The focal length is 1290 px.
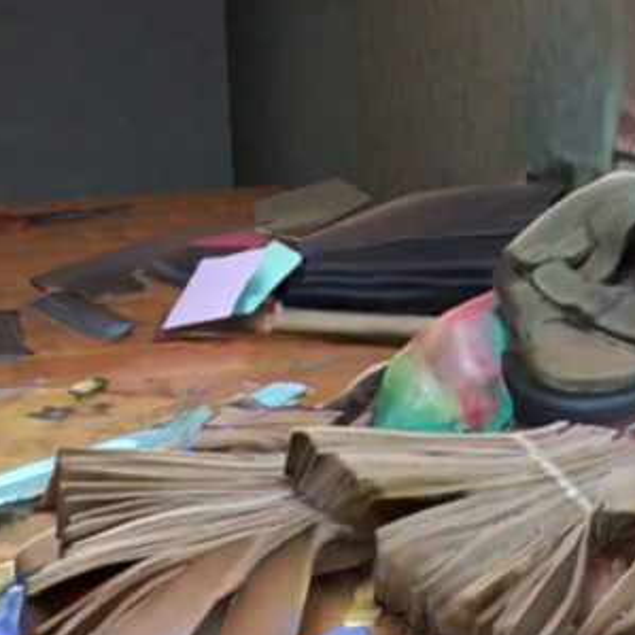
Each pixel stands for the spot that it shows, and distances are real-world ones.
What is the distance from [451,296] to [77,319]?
0.319m

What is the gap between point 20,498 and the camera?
0.659 metres

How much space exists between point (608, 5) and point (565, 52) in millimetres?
95

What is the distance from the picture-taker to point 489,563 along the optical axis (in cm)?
52.0

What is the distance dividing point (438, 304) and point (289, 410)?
31.0 cm

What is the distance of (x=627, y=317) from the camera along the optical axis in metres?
0.676

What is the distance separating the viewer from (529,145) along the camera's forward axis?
1.292m

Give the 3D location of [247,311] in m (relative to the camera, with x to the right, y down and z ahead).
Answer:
(-0.053, -0.005, 0.994)

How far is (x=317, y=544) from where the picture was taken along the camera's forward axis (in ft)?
1.772

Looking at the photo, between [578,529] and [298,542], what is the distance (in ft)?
0.381

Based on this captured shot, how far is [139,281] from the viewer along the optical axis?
4.011ft

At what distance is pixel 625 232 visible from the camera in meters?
0.723

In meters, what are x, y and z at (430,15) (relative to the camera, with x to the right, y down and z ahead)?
(0.138, -0.371, 1.572)

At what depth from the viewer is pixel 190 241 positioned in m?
1.363

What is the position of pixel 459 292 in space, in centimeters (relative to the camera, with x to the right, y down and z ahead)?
(11.0, -2.0, 99.4)

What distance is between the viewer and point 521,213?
1102 mm
